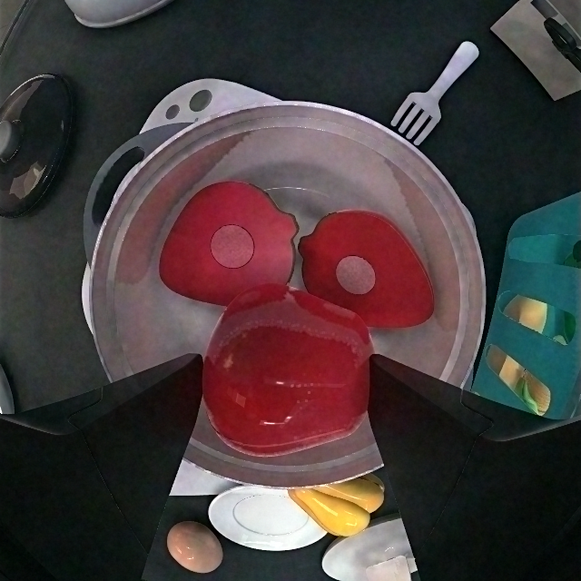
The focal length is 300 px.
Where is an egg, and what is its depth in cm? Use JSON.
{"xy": [189, 543], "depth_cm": 17.1}
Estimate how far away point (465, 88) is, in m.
0.143
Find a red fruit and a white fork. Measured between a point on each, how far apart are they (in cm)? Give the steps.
Red fruit: at (302, 356), depth: about 7.4 cm
White fork: at (468, 49), depth: about 12.9 cm
Difference across the image: about 20.9 cm
Depth difference = 12.9 - 7.4 = 5.5 cm
Straight-line distance = sqrt(difference across the image^2 + depth difference^2) = sqrt(20.9^2 + 5.5^2) = 21.6 cm
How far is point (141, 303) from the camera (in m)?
0.101
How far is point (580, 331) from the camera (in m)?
0.078
